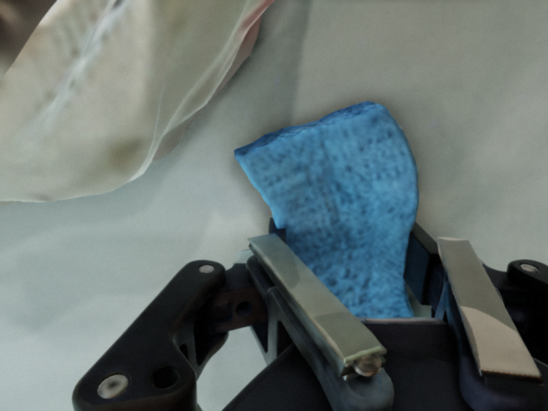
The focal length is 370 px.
<question>Which sits further from the lens, the surface at <81, 174> or the surface at <182, 358>?</question>
<answer>That's the surface at <81, 174>.</answer>
<question>In this picture, how far from the camera is the surface at <373, 184>, in inches?</question>
<answer>It's 5.7 inches away.</answer>
<question>How far away does the surface at <455, 293> sit from the point where this was shot, in inches?</question>
<answer>Its depth is about 3.5 inches.</answer>
